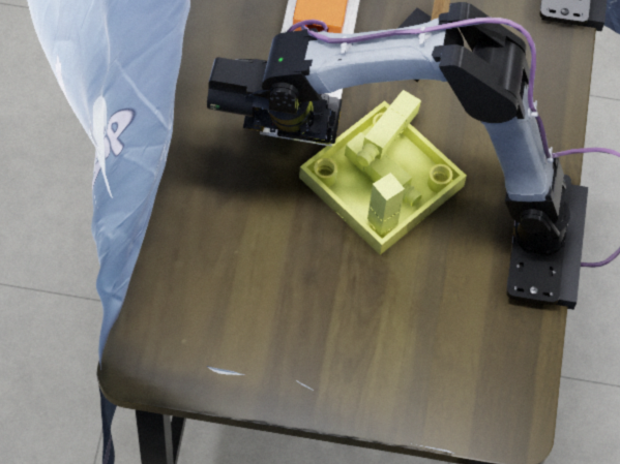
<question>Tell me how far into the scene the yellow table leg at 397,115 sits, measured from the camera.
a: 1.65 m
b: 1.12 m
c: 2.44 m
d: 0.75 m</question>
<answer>c</answer>
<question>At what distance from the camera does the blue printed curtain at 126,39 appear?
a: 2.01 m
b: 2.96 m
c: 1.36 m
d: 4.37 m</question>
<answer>a</answer>
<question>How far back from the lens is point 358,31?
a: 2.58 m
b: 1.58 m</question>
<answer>a</answer>
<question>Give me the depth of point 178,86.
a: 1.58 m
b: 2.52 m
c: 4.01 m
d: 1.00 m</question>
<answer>b</answer>
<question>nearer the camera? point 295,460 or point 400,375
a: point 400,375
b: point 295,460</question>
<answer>a</answer>
